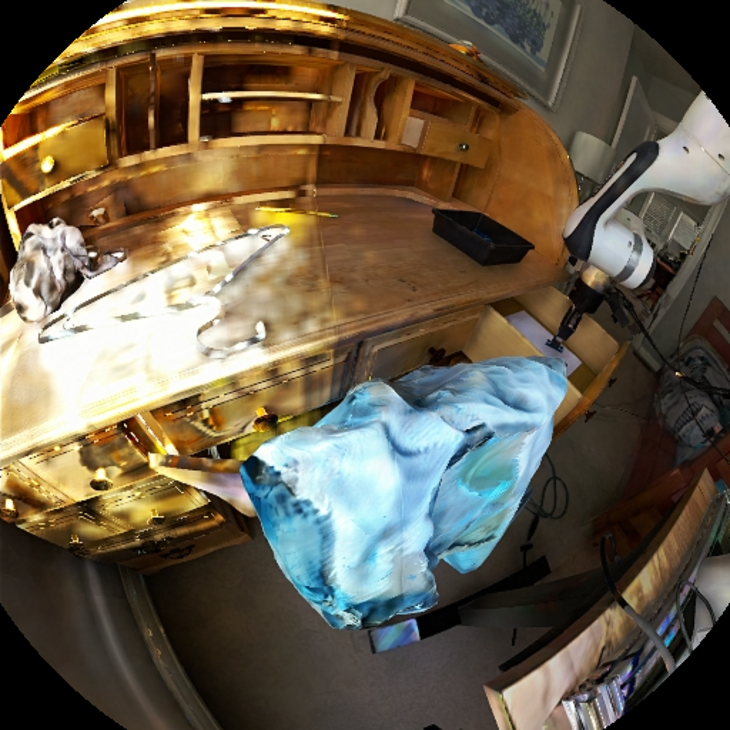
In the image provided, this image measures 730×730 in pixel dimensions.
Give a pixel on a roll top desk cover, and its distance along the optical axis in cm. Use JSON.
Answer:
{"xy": [464, 74], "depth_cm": 40.4}

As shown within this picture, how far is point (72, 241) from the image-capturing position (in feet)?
0.87

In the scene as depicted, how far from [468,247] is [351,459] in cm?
49.3

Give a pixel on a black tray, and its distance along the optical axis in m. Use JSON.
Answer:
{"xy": [462, 235], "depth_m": 0.503}

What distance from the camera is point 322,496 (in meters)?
0.13

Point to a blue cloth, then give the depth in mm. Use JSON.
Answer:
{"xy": [337, 505], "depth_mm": 125}

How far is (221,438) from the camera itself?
326mm

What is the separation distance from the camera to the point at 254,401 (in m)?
0.31

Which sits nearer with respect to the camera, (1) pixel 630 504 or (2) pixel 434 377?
(2) pixel 434 377

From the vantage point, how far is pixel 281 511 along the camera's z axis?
123mm

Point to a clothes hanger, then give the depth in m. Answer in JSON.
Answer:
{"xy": [198, 300], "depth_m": 0.299}

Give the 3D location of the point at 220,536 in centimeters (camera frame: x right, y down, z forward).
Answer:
(-36.5, 43.4, 61.1)

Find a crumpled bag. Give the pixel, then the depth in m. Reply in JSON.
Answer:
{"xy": [36, 285], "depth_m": 0.206}

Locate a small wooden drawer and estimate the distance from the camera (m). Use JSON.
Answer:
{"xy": [94, 161], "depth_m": 0.241}

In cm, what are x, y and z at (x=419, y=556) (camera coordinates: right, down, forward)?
(2.9, 10.0, 13.3)

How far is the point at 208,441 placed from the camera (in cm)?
31.6

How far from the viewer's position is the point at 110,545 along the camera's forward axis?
0.35 metres

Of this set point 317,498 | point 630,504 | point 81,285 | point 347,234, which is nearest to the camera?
point 317,498

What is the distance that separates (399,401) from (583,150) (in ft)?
5.82

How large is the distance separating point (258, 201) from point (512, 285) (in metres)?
0.55

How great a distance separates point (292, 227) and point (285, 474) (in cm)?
46.3

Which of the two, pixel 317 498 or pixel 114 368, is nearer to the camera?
pixel 317 498

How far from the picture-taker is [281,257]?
1.315 ft
